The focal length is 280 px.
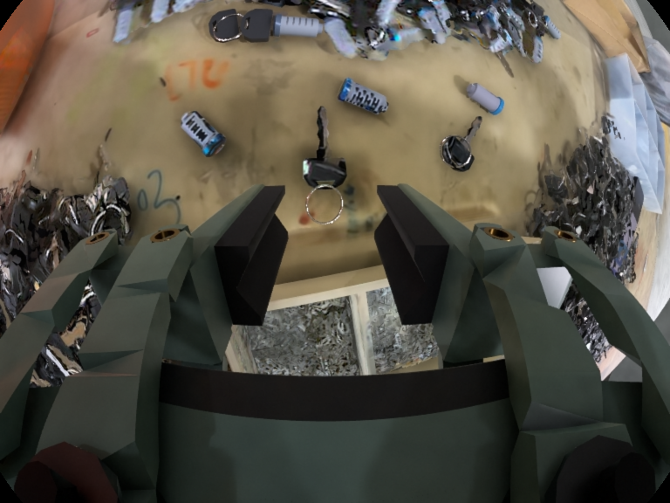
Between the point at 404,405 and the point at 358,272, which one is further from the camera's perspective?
the point at 358,272

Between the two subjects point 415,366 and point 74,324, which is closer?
point 74,324

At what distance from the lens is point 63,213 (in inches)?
4.49

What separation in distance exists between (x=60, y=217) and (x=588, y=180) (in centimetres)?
50.2

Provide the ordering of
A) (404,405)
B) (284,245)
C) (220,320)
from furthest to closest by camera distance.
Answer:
(284,245)
(220,320)
(404,405)

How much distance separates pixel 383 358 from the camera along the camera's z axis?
188 millimetres

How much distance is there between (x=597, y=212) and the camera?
0.20 m

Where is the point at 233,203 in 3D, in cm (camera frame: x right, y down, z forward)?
(-2.9, -1.4, 7.6)

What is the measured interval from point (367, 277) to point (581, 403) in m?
0.15

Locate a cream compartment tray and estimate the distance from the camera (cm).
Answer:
[357, 292], 15.0 cm

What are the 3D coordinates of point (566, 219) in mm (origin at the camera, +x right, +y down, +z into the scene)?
(232, -32, 208)

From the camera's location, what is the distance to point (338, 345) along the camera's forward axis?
185mm

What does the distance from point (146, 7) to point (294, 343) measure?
0.864 ft

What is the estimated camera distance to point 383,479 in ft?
0.05

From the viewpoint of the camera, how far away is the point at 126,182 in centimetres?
13.7

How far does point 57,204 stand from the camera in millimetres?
113

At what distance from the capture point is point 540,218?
8.32 inches

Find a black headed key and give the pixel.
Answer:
[331,168]
